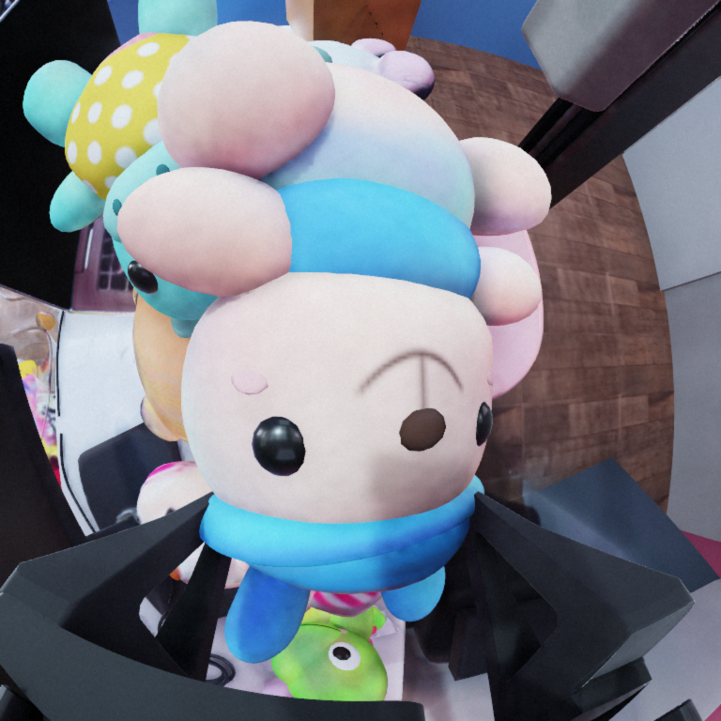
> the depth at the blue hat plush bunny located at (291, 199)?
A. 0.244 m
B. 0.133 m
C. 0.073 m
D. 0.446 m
C.
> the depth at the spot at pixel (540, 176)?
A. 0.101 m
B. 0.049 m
A.
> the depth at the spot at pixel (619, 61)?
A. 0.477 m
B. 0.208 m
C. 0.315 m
B.
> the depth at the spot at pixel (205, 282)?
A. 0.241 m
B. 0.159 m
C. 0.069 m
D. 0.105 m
C.
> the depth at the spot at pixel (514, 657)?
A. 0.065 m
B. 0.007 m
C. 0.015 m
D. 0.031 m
A.
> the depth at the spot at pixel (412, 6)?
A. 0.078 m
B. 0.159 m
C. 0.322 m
C.
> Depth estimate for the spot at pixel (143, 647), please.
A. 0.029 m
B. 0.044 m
B.
